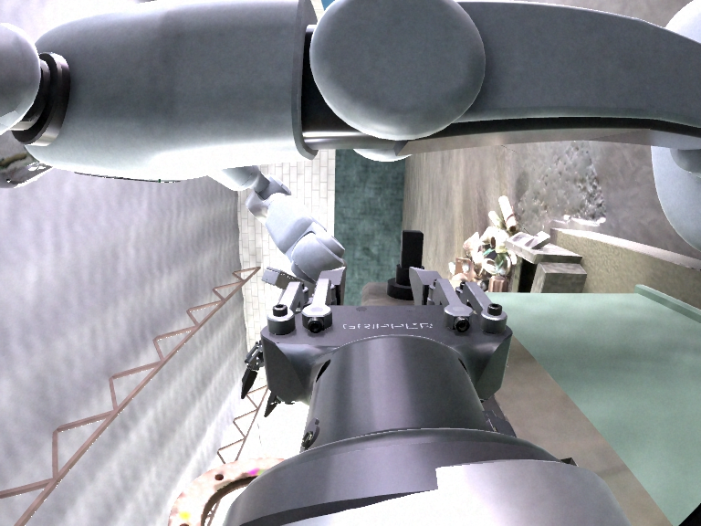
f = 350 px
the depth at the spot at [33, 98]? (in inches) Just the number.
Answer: 7.7
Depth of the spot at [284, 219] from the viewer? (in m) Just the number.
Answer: 0.716
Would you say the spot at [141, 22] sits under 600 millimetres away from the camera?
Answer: Yes
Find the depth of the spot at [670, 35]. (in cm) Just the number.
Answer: 21.8
